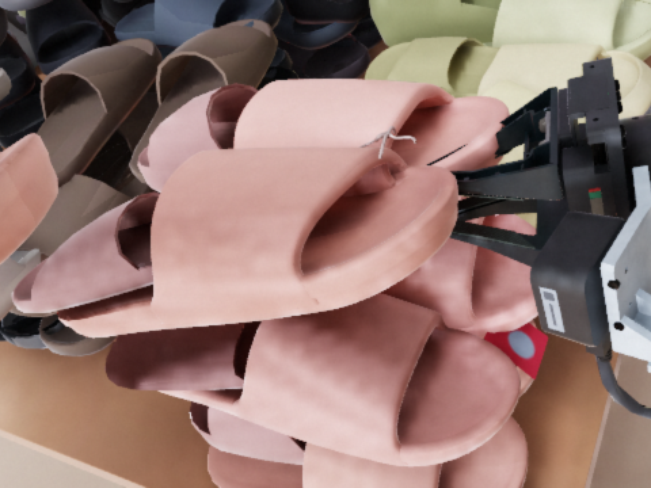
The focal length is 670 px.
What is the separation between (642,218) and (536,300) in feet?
0.17

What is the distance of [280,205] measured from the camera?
320 mm

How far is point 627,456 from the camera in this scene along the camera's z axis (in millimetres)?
1212

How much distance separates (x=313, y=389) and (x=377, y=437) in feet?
0.14

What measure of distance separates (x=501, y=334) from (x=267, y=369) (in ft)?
0.48

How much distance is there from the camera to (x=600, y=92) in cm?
30.2

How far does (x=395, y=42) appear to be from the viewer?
2.475 feet

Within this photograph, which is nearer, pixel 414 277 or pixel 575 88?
pixel 575 88

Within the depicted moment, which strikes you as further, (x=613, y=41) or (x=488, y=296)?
(x=613, y=41)

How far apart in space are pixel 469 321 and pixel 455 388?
0.04 m

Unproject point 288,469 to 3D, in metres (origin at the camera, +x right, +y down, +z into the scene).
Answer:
(-0.028, 0.169, 0.504)

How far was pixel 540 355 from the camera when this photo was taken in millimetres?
419

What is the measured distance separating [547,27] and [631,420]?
0.90 m

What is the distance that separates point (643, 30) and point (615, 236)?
0.46 meters

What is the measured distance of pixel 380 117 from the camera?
374 millimetres

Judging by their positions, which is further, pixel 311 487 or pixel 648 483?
pixel 648 483

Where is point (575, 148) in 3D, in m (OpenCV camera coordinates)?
(0.114, -0.044, 0.308)

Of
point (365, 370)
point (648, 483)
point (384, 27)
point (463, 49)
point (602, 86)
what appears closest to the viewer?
point (602, 86)

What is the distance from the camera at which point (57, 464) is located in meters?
1.57

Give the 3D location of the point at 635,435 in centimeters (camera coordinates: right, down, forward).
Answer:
(56.7, 35.1, 123.4)

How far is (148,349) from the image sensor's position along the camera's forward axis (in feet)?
1.52

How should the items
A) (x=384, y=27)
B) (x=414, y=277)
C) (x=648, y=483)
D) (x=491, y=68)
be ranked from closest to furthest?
1. (x=414, y=277)
2. (x=491, y=68)
3. (x=384, y=27)
4. (x=648, y=483)

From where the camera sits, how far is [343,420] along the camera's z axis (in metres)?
0.37
